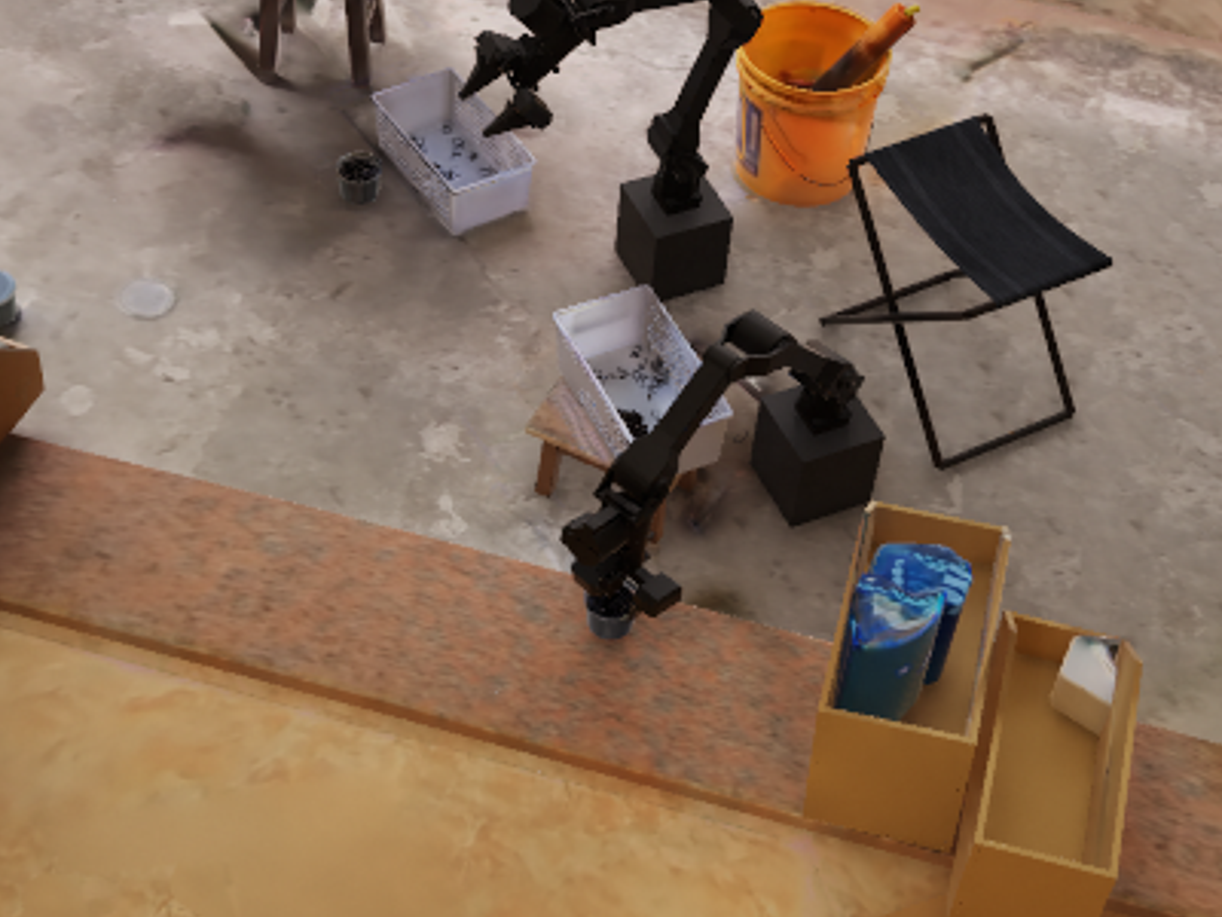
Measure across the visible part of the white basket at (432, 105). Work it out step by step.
Physical size ≈ 30.4 cm
Opposite edges: (400, 85), (509, 213)
Size in the image = √((509 - 400)² + (213 - 85)²) = 168 px
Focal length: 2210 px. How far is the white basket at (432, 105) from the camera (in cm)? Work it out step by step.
Depth = focal length · physical size / size in the image = 2210 · 30.4 / 168 = 399.9 cm
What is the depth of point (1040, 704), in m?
3.092
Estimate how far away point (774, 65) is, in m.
3.902
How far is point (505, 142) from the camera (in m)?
3.790
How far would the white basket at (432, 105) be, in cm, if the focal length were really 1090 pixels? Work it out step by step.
Depth = focal length · physical size / size in the image = 1090 · 30.4 / 168 = 197.2 cm
